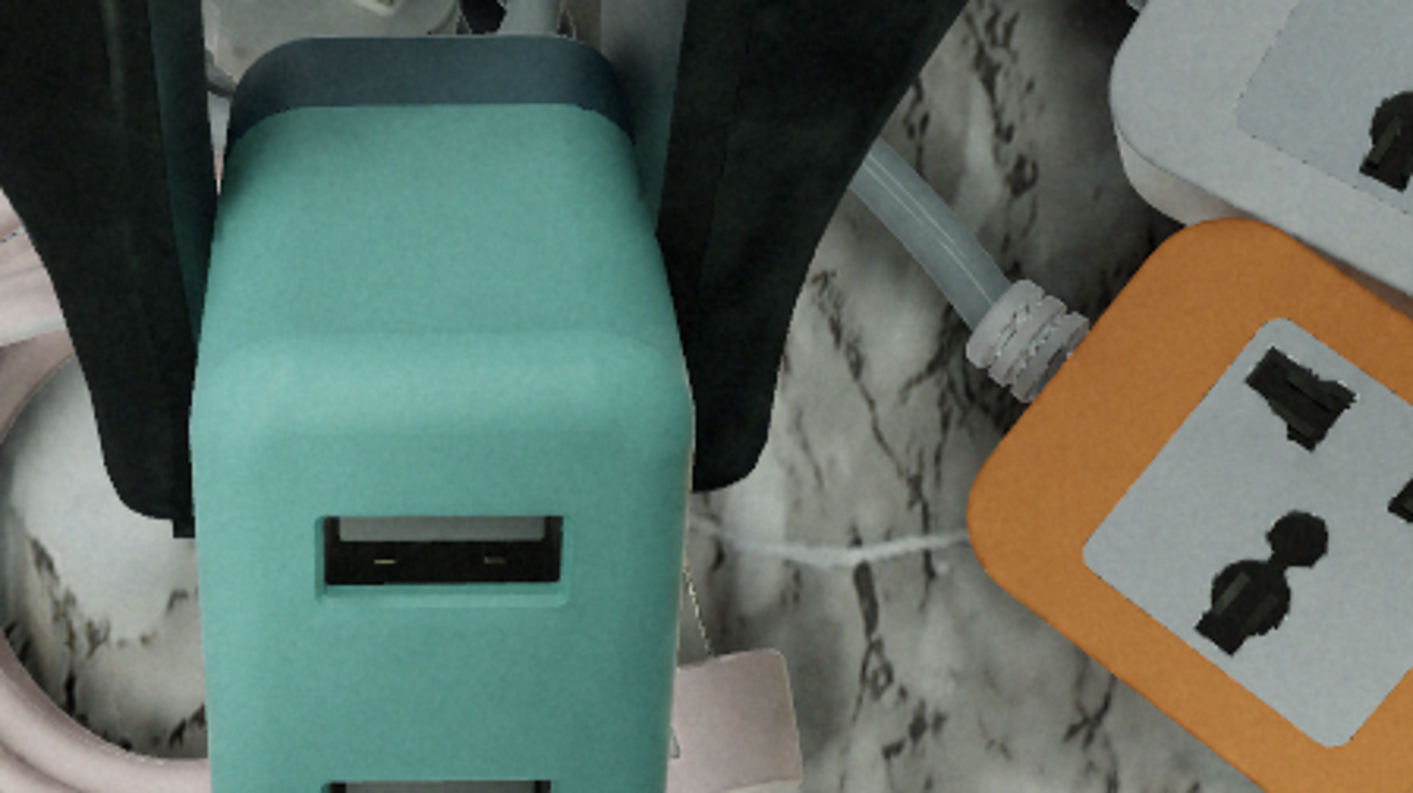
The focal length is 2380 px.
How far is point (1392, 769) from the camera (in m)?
0.251
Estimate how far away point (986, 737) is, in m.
0.296
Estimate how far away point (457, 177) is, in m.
0.138
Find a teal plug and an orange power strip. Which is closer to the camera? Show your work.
Teal plug: at (523, 476), depth ≈ 12.3 cm
Orange power strip: at (1361, 618), depth ≈ 25.3 cm
Depths: 12.3 < 25.3
Closer to the camera: teal plug
